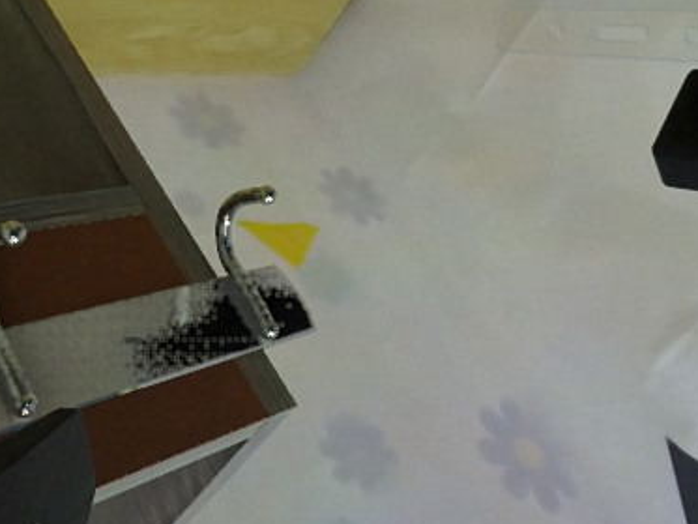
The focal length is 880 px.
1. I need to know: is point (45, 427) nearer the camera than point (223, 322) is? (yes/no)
Yes
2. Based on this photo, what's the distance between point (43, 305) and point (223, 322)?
0.053 meters
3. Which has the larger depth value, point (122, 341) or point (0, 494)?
Point (122, 341)
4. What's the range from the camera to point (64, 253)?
0.255 meters
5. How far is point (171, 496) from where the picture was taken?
0.300 meters
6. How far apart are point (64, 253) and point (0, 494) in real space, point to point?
0.170 meters
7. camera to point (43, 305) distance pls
0.241 meters
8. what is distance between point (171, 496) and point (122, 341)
0.078 meters
